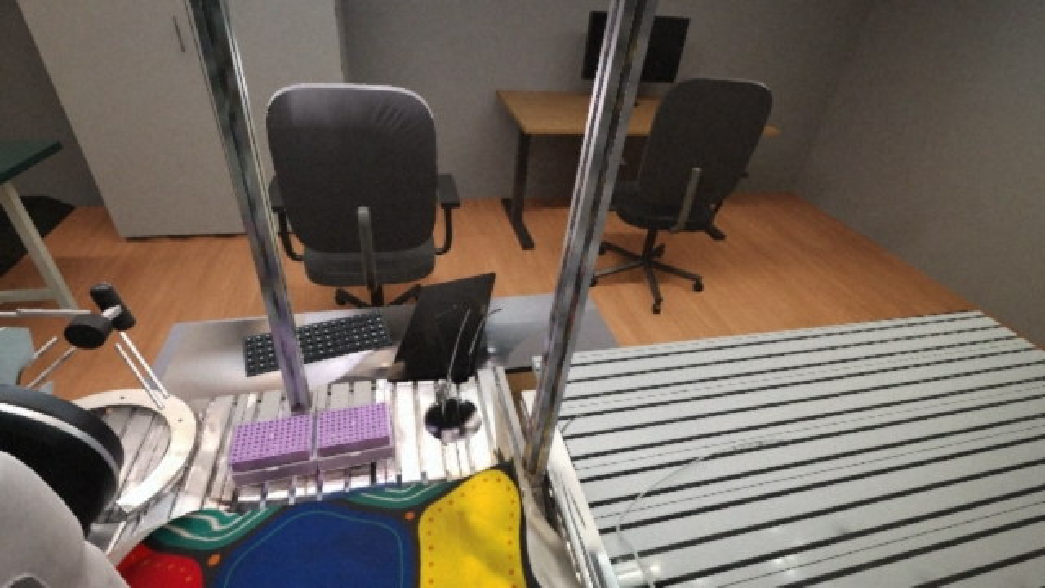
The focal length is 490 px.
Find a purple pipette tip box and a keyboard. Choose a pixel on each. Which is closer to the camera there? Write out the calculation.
Purple pipette tip box: pixel (348, 425), depth: about 79.8 cm
Keyboard: pixel (373, 334), depth: about 107.0 cm
Depths: 79.8 < 107.0
Answer: purple pipette tip box
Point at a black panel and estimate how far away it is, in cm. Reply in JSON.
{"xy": [448, 327], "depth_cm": 106.1}
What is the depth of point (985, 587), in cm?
65.9
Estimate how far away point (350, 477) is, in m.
0.789
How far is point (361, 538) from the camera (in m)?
0.711
